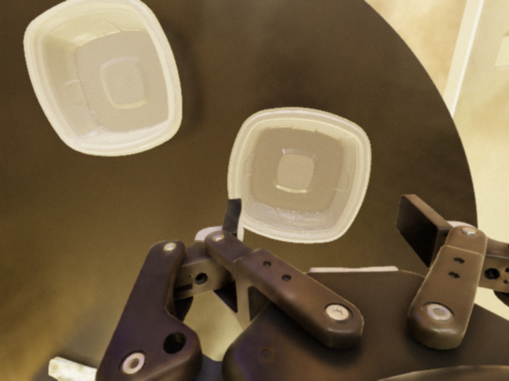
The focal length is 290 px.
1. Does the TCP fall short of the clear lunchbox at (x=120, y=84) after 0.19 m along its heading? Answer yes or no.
Yes.
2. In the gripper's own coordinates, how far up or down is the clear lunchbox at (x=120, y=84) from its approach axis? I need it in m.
0.056 m up.
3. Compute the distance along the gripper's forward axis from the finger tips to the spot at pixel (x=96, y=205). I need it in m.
Approximately 0.254 m.
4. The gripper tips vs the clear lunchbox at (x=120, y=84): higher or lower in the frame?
Lower.
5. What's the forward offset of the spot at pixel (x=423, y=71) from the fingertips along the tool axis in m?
Approximately 0.237 m.
